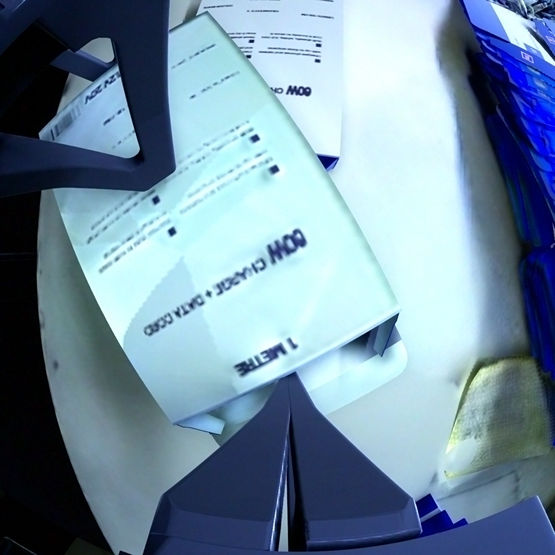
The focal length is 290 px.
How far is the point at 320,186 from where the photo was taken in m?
0.091

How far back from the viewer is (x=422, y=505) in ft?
0.549

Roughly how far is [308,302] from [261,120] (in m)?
0.065

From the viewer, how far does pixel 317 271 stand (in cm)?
9.3

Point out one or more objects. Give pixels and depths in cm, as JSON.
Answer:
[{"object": "cream sheet", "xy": [517, 428], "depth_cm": 16.5}]

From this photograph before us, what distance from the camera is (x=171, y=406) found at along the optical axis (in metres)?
0.099

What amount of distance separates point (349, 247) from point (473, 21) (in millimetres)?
219

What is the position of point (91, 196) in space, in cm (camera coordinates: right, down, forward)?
(-7.4, -3.2, 9.4)

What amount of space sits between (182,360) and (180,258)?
0.122ft

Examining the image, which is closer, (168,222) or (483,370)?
(168,222)

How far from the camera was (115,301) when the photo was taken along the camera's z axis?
0.317 feet

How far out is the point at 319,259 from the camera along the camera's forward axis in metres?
0.093

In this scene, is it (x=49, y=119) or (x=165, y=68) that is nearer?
(x=165, y=68)

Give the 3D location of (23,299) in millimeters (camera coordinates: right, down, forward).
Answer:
(-455, 39, 367)

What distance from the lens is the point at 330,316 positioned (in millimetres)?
94

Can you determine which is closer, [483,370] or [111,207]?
[111,207]

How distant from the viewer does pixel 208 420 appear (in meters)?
0.111

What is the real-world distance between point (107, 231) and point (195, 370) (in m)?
0.062
